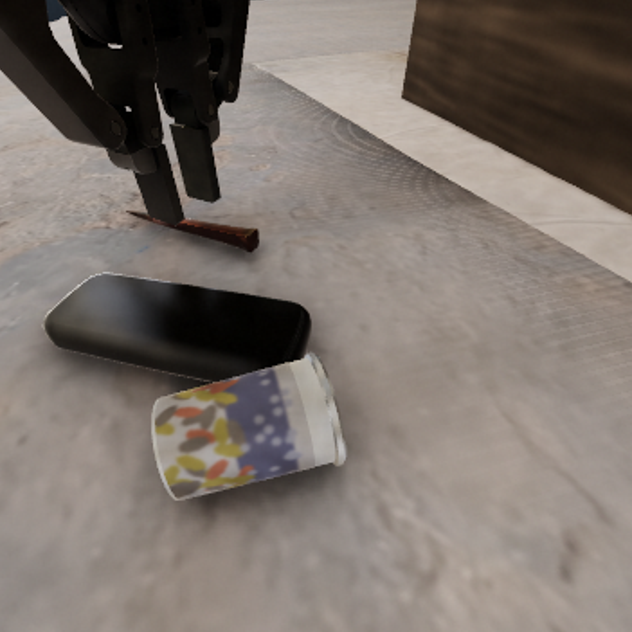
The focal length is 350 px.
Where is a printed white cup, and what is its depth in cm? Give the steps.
Pixel: (254, 415)
Edge pixels: (153, 447), (338, 406)
Apparent size = √((338 - 153)² + (447 - 406)²) = 189 px
Real size ≈ 4.9 cm
Distance = focal length · real size / apparent size = 350 · 4.9 / 189 = 9.1 cm
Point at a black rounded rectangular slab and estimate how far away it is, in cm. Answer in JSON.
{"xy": [231, 334], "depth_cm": 14.0}
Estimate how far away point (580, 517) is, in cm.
10.4
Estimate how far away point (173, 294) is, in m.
0.158
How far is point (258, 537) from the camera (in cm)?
10.3
